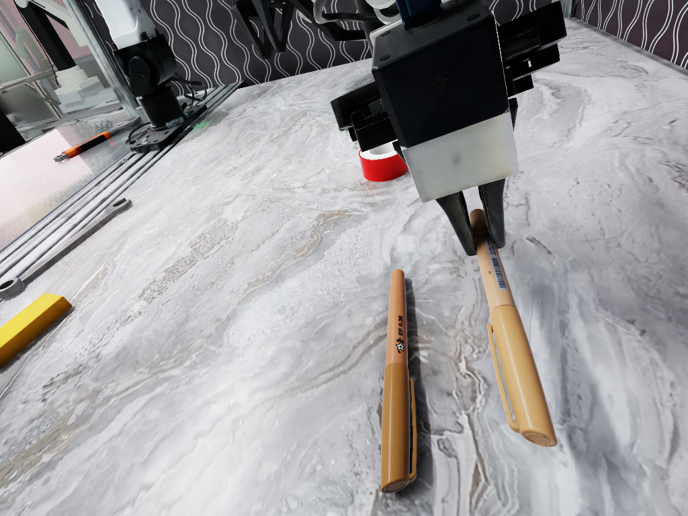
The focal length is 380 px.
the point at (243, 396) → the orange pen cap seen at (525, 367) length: 151 mm
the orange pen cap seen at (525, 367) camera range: 148 mm
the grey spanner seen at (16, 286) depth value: 373 mm
